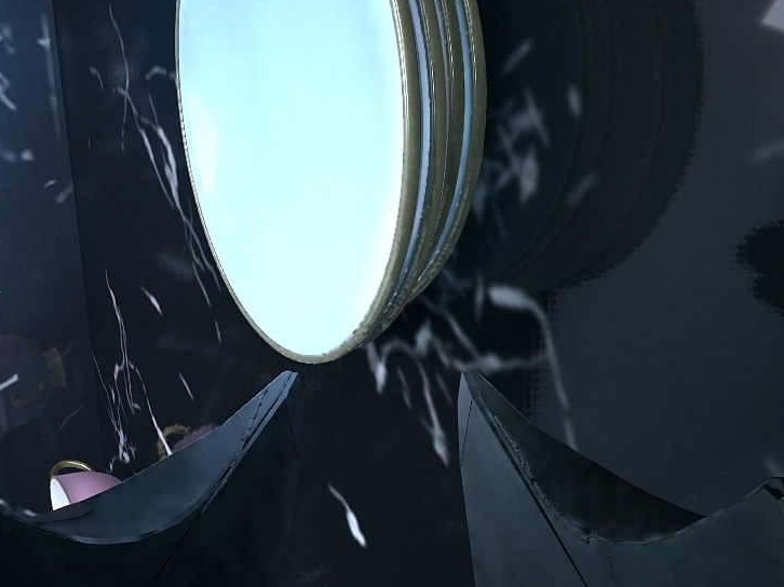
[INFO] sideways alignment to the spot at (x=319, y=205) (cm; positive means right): -1.9
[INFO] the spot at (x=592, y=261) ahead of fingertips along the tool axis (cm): 4.8
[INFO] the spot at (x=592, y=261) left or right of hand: right
